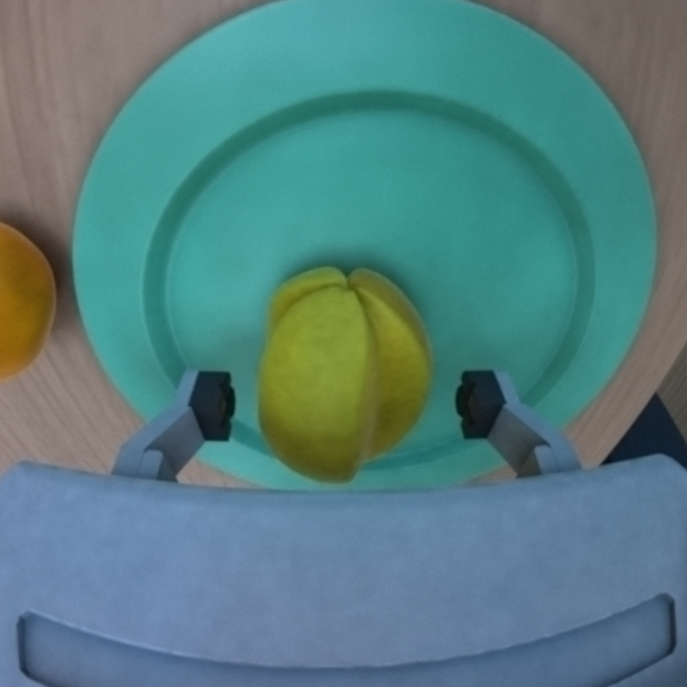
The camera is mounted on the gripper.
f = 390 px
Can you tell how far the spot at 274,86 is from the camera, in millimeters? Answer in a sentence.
The z-distance from the camera to the spot at 274,86 is 88 millimeters.

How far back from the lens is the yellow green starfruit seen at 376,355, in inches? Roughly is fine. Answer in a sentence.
From the lens, the yellow green starfruit seen at 376,355 is about 4 inches away.

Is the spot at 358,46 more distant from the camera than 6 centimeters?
yes

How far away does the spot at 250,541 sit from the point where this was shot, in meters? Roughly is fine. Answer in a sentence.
The z-distance from the camera to the spot at 250,541 is 0.07 meters.

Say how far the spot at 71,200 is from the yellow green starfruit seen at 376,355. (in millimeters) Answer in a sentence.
From the spot at 71,200 to the yellow green starfruit seen at 376,355 it is 128 millimeters.

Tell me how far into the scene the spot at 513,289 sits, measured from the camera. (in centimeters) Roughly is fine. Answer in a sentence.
The distance between the lens and the spot at 513,289 is 14 centimeters.

